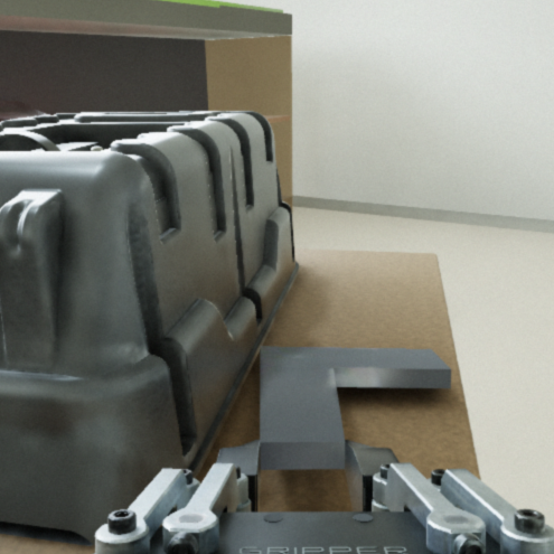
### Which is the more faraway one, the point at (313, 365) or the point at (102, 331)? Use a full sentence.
From the camera's viewpoint, the farther of the point at (313, 365) and the point at (102, 331) is the point at (313, 365).

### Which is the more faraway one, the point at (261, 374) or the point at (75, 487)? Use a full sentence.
From the camera's viewpoint, the farther of the point at (261, 374) and the point at (75, 487) is the point at (261, 374).

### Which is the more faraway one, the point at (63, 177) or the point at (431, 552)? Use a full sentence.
From the camera's viewpoint, the farther of the point at (63, 177) and the point at (431, 552) is the point at (63, 177).

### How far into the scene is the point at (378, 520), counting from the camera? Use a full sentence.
Looking through the camera, the point at (378, 520) is about 13.2 centimeters away.

